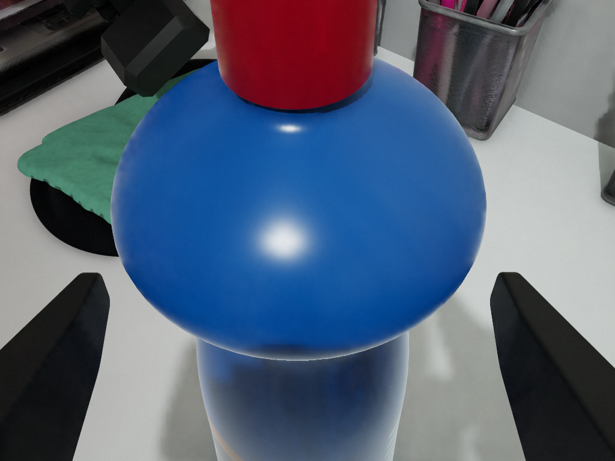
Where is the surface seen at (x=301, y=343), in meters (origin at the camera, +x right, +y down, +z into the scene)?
(-0.001, 0.019, 0.094)

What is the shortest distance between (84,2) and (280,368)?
330 millimetres

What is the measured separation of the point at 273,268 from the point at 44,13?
1.749ft

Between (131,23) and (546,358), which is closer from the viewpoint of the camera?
(546,358)

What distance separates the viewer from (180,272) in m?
0.09

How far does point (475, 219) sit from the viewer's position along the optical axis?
0.10 metres

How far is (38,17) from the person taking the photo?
1.705 ft

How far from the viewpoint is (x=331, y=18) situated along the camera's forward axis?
79mm

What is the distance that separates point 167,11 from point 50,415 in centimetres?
29.1

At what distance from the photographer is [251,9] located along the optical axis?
0.08m

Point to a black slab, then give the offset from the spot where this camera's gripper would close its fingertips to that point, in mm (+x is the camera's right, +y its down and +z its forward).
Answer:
(21, 84), offset (-239, -136, 354)

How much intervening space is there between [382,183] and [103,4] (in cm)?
34.7

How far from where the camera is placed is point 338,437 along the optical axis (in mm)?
149

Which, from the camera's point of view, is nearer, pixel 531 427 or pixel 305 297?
pixel 305 297

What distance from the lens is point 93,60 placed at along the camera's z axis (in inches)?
19.93

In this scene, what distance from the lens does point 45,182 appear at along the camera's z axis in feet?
1.34

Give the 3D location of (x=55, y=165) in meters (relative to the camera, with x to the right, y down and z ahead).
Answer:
(-0.170, -0.044, 0.386)

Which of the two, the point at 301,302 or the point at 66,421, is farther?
the point at 66,421
